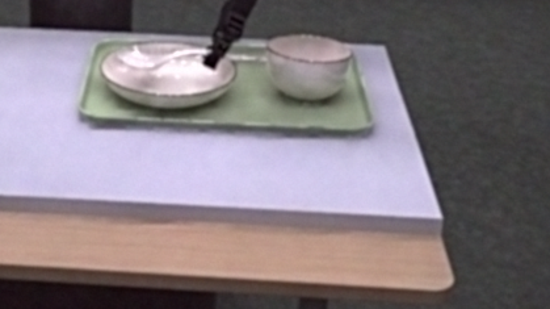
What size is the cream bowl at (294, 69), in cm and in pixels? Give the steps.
True size ~ 10.4 cm
Edge pixels: (267, 69), (348, 69)
Apparent size = 348 - 267 = 81 px
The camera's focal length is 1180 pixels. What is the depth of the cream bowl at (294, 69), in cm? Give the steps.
Distance = focal length * true size / apparent size = 1180 * 10.4 / 81 = 151.5 cm
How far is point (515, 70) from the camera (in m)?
3.29
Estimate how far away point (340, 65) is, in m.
1.51
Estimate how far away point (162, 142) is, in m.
1.44
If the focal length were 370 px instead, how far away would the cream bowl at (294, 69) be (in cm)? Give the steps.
Distance = focal length * true size / apparent size = 370 * 10.4 / 81 = 47.5 cm
